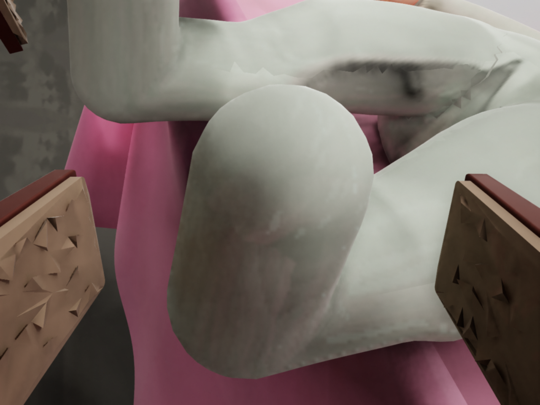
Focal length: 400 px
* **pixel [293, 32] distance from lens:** 15.3 centimetres
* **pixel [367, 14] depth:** 16.3 centimetres
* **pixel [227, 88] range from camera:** 13.9 centimetres
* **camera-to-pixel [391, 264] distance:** 8.8 centimetres
